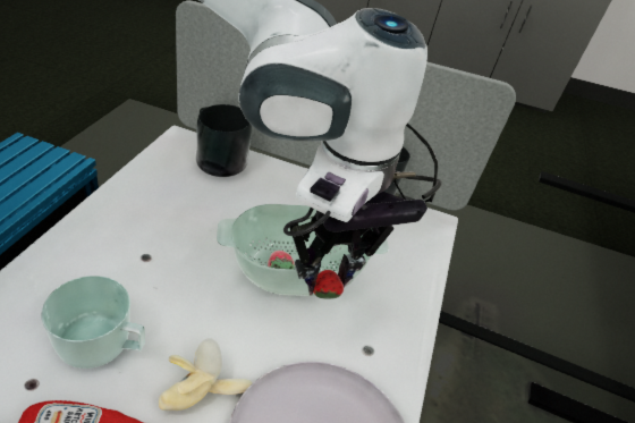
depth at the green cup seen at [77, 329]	821 mm
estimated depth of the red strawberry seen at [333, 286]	714 mm
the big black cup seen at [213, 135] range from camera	1101 mm
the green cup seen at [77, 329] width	125 mm
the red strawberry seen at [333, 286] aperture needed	40 mm
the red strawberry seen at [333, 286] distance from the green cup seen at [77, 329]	430 mm
